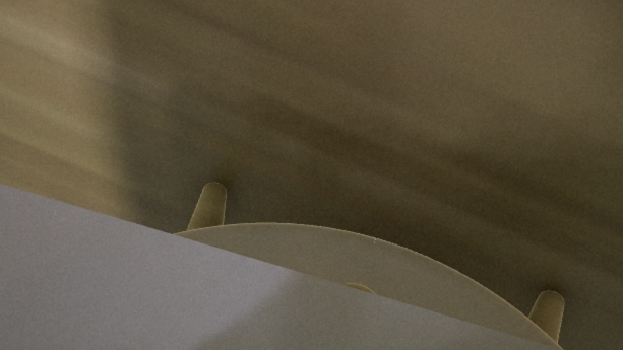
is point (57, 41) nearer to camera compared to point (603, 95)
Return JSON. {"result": false}
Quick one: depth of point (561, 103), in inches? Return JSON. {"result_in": 8.1}
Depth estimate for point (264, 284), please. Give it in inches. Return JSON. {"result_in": 5.2}
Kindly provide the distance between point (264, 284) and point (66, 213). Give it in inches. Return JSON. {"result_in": 1.6}
